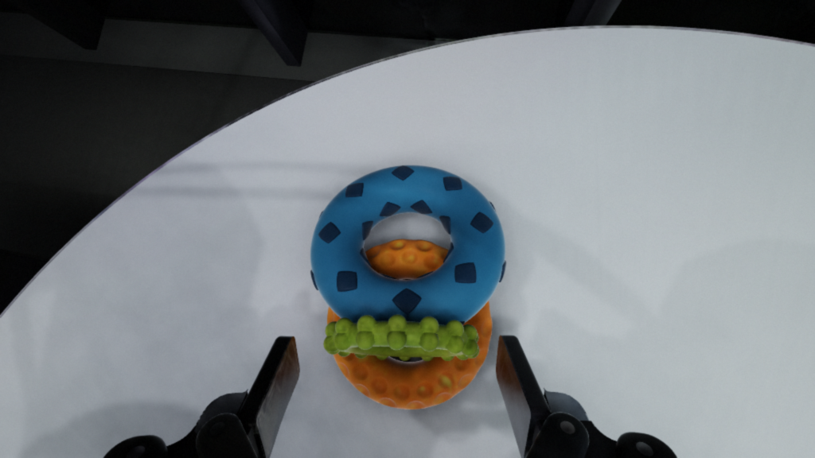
the surface at (189, 187) forward offset from the jaw tips along the gripper's pointing direction ... 9.0 cm
the surface at (683, 196) lateral position vs fingertips ... Right: 15.9 cm
the surface at (805, 294) from gripper fingertips ... 21.3 cm
pre-approach fingertip alignment for the surface at (189, 187) ... Left: 14.0 cm / up: 5.0 cm
fingertip plane to the surface at (683, 196) ... 5.6 cm
